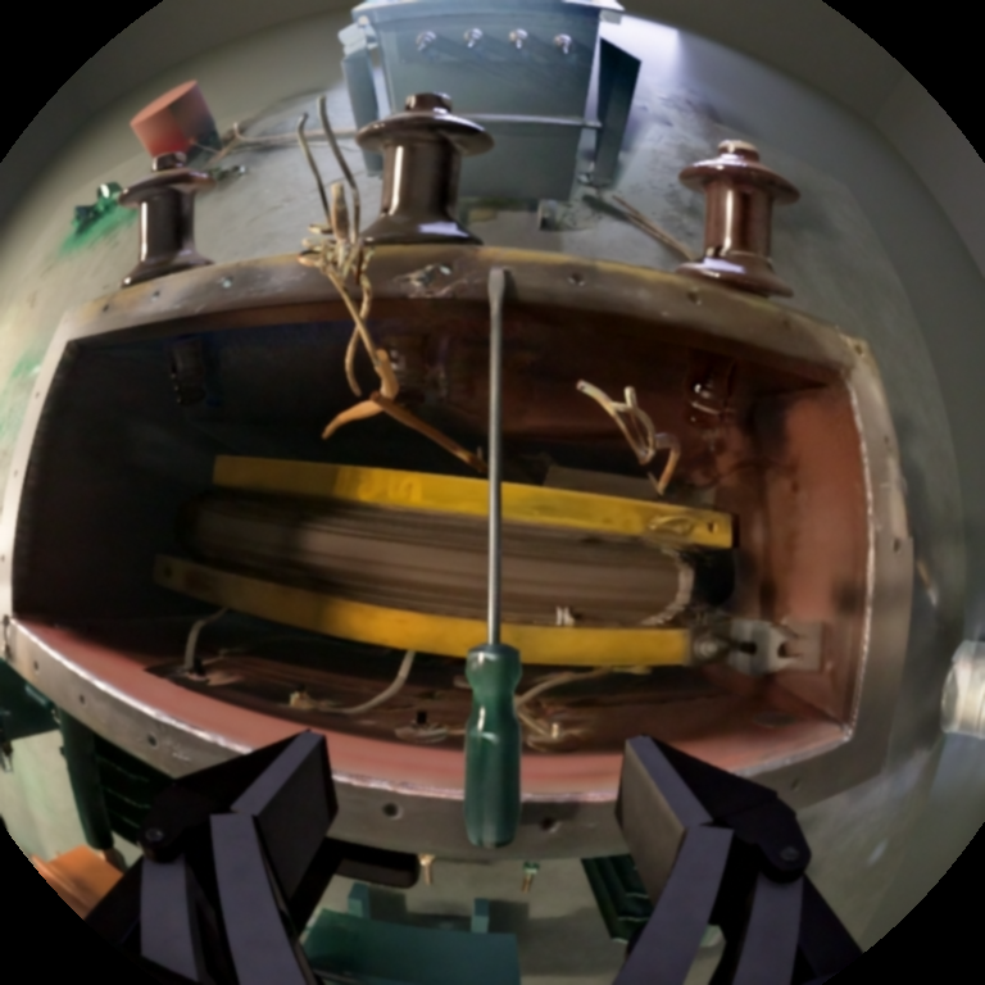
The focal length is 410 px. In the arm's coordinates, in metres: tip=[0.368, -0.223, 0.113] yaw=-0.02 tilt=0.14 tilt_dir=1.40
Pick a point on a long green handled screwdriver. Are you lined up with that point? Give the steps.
Long green handled screwdriver: at (490, 711)
Spot straight below the gripper: (479, 681)
Gap right in the picture ≈ 0.005 m
Gap up in the picture ≈ -0.017 m
Picture right, in the arm's axes = (cos(yaw), sin(yaw)) = (cos(-0.02), sin(-0.02)) = (1.000, -0.020)
Picture up, in the arm's axes = (-sin(yaw), cos(yaw)) = (0.020, 1.000)
Move = gap right × picture right + gap up × picture up = 0.005 × (1.000, -0.020) + (-0.017) × (0.020, 1.000) = (0.005, -0.017) m
Goal = tip + move = (0.368, -0.223) + (0.005, -0.017) = (0.373, -0.240) m
Distance to move = √(0.005² + (-0.017)²) = 0.018 m
Lined up (within 0.02 m)? 0.018 < 0.02, so yes
